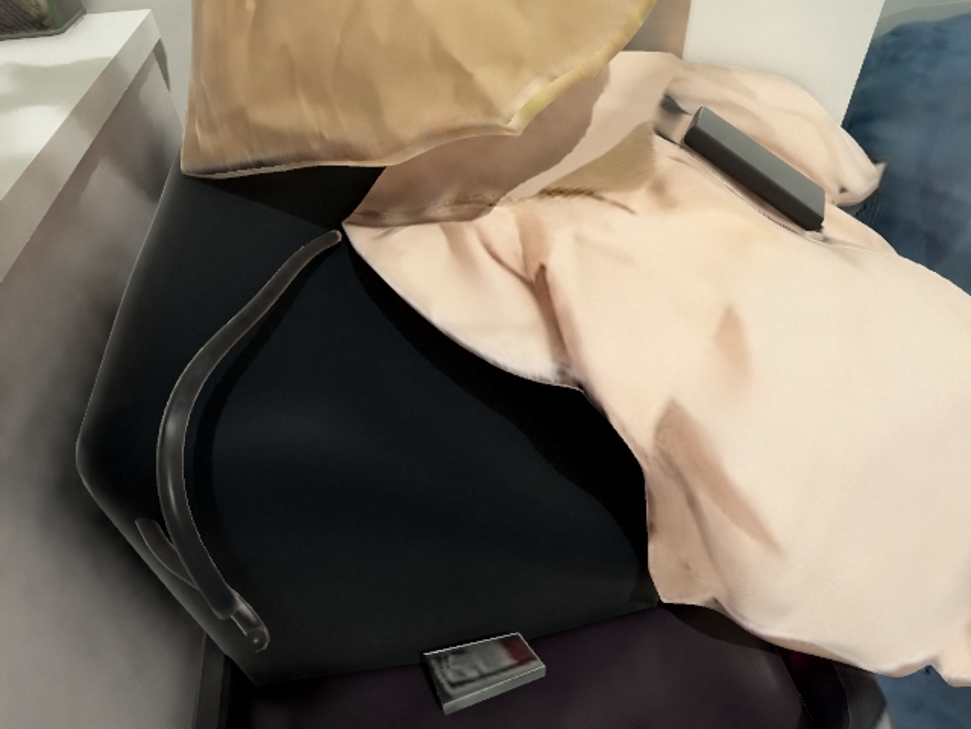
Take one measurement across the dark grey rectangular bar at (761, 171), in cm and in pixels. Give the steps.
Actual span ≈ 7.1 cm
Endpoints: (691, 121), (823, 216)
Apparent span = √((823 − 691)² + (216 − 121)²) = 163 px
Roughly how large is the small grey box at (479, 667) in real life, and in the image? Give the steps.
Actual span ≈ 5.0 cm
Endpoints: (434, 685), (530, 649)
Apparent span = √((530 − 434)² + (685 − 649)²) = 103 px
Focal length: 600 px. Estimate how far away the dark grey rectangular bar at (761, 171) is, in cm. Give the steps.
Depth = focal length × actual span / apparent span = 600 × 7.1 / 163 = 26.1 cm
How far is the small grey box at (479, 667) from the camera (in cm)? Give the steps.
Depth = focal length × actual span / apparent span = 600 × 5.0 / 103 = 29.1 cm
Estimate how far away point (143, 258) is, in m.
0.28
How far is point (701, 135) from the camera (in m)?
0.26
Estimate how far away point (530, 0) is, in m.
0.19
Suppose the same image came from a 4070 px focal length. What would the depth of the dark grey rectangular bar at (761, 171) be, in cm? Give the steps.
Depth = focal length × actual span / apparent span = 4070 × 7.1 / 163 = 177.3 cm
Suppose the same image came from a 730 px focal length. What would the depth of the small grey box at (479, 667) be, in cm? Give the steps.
Depth = focal length × actual span / apparent span = 730 × 5.0 / 103 = 35.4 cm
